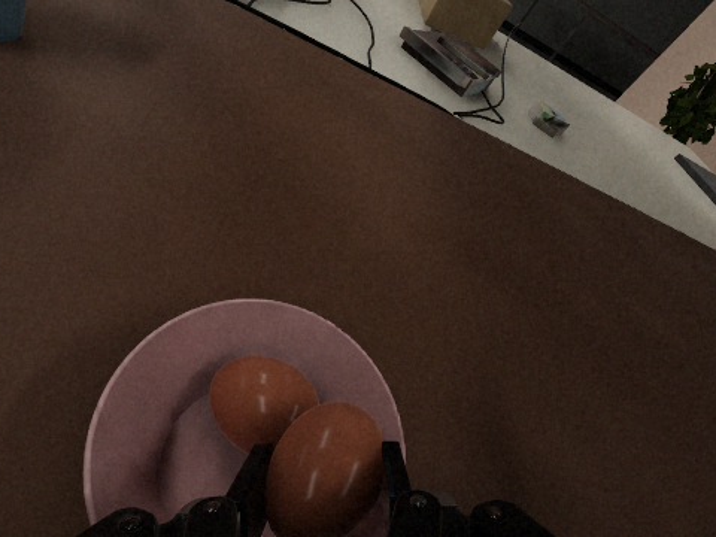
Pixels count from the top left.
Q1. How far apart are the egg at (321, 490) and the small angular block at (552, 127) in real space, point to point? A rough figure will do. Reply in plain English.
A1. A string stretched from the egg at (321, 490) to the small angular block at (552, 127) would measure 30 inches.

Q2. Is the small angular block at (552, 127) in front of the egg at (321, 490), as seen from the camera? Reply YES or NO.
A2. NO

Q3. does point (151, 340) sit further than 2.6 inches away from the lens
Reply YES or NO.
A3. YES

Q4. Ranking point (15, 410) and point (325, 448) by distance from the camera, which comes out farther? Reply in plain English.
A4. Of point (15, 410) and point (325, 448), the more distant from the viewpoint is point (15, 410).

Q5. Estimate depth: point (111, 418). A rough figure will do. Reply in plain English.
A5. In camera coordinates, point (111, 418) has a depth of 6 inches.

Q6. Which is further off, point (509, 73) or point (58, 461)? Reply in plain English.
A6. Measured from the camera, the farther of point (509, 73) and point (58, 461) is point (509, 73).

